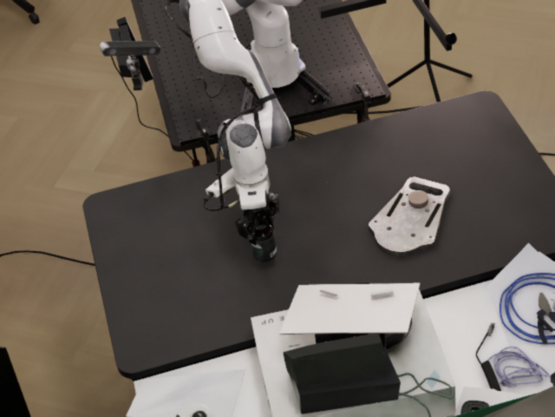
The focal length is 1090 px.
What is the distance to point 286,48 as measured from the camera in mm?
3280

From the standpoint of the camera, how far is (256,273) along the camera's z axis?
2.926 meters

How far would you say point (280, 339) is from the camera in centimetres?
264.4

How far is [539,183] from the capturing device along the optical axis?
10.010 feet

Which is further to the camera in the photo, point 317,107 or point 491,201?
point 317,107

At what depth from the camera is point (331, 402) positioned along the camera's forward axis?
8.080 ft

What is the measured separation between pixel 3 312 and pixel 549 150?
2.141 m

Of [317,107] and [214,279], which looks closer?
[214,279]

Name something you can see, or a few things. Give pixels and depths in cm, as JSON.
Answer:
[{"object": "black box", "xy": [313, 366], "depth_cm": 242.8}, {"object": "black tripod stand", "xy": [427, 43], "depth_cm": 420.1}, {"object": "white board", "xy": [310, 310], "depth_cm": 258.9}, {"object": "blue coiled cable", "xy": [506, 307], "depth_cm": 277.2}, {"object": "bottle", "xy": [264, 241], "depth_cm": 285.1}]

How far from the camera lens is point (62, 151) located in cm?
451.4

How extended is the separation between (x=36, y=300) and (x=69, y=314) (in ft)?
0.501

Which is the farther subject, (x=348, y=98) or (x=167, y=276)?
(x=348, y=98)

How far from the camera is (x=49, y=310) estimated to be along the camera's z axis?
389.7cm

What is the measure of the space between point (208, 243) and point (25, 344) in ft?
3.613

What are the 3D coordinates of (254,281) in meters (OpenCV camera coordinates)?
(-0.061, 0.193, 2.906)

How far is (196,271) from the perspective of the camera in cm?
295.3

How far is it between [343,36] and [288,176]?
637mm

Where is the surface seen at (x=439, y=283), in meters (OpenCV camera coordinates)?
(0.420, 0.195, 2.832)
